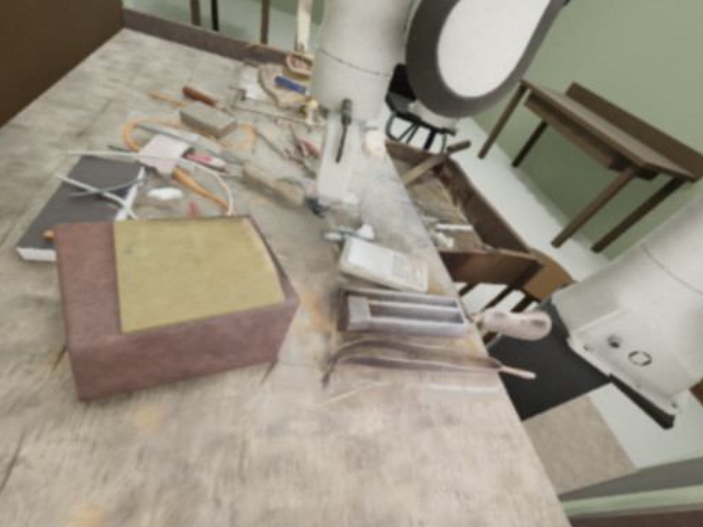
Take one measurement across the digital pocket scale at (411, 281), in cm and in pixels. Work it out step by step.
Real size ≈ 12.7 cm
Edge pixels: (341, 252), (428, 280)
Apparent size = √((428 - 341)² + (280 - 252)²) = 91 px
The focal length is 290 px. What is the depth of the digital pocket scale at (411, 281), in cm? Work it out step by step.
Distance = focal length · real size / apparent size = 290 · 12.7 / 91 = 40.5 cm
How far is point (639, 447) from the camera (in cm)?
129.8
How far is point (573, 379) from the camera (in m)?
0.472
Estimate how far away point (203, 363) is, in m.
0.240
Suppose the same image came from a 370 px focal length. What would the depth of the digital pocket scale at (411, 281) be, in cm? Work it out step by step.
Distance = focal length · real size / apparent size = 370 · 12.7 / 91 = 51.6 cm
